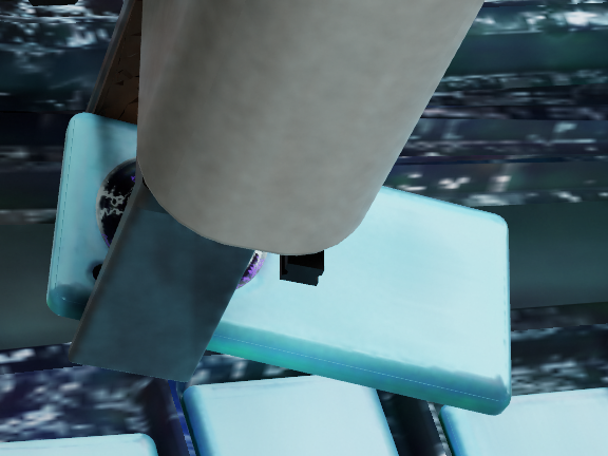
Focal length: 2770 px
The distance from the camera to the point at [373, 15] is 45 centimetres.
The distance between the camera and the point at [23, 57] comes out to 71 centimetres.
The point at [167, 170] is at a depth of 49 centimetres.
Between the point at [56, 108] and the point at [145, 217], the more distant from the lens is the point at [56, 108].
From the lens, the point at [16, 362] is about 73 centimetres away.
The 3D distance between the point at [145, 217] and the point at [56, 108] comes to 17 centimetres.
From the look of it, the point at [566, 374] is 79 centimetres from the camera.
